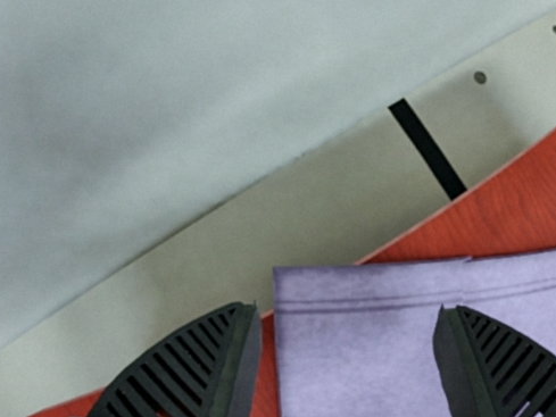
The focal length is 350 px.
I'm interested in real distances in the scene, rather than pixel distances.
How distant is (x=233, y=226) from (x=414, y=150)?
15.0 centimetres

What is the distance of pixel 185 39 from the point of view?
0.085 meters

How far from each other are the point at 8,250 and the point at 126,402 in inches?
3.76

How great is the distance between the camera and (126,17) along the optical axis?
0.219ft

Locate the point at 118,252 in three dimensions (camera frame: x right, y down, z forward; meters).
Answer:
(-0.110, 0.032, 0.222)

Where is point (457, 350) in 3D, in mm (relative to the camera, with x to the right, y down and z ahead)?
(49, 43, 85)

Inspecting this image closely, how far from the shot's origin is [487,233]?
0.139 metres

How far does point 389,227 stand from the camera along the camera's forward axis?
24.6 centimetres

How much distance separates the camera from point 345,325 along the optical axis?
137 millimetres

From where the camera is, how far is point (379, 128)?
255 millimetres

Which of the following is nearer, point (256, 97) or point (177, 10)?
point (177, 10)

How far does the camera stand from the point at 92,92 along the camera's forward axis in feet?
0.272

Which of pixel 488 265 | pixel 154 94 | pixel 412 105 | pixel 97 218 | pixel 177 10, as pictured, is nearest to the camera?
pixel 177 10

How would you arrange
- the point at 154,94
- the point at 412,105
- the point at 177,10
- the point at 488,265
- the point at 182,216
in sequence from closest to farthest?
the point at 177,10 → the point at 154,94 → the point at 488,265 → the point at 182,216 → the point at 412,105

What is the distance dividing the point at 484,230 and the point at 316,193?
0.442 ft

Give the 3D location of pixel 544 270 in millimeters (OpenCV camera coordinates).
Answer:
(123, 34, 128)

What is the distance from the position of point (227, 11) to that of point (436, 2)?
4.35 inches

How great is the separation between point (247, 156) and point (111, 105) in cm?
10.8

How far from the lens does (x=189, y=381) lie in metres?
0.085

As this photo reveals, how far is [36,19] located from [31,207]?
0.083 meters

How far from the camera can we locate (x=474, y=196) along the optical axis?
141mm

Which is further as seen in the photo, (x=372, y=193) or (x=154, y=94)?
(x=372, y=193)

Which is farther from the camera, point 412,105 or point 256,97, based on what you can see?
point 412,105
